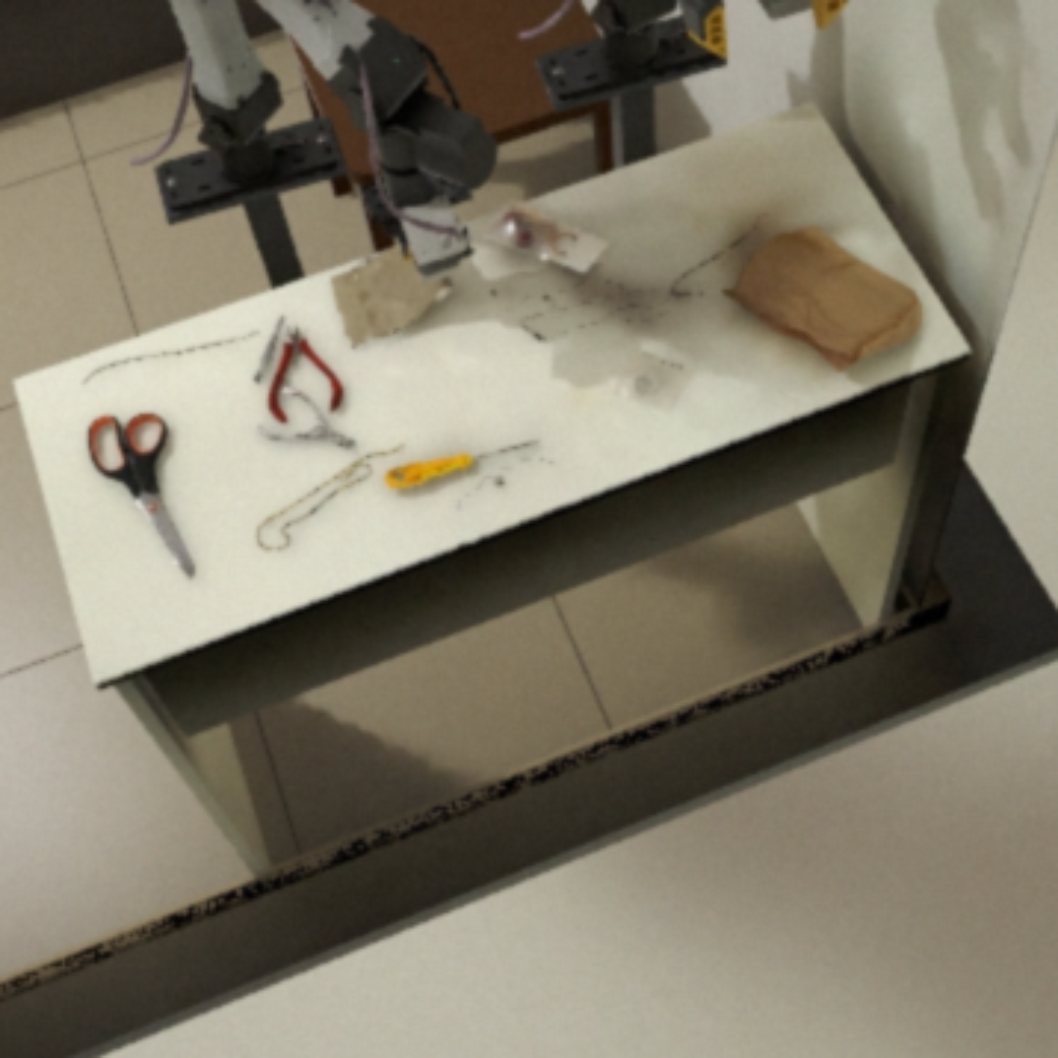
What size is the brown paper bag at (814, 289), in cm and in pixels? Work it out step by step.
True size: about 18.0 cm
Edge pixels: (753, 249), (897, 345)
Size in the image = sqrt((897 - 753)^2 + (345 - 249)^2) = 173 px
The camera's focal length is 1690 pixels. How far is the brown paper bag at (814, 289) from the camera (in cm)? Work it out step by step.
Distance from the camera = focal length * true size / size in the image = 1690 * 18.0 / 173 = 175.8 cm
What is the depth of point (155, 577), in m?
1.663
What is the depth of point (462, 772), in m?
2.301
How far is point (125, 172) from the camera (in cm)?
292.2
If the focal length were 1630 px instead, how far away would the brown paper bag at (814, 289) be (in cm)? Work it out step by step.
Distance from the camera = focal length * true size / size in the image = 1630 * 18.0 / 173 = 169.6 cm
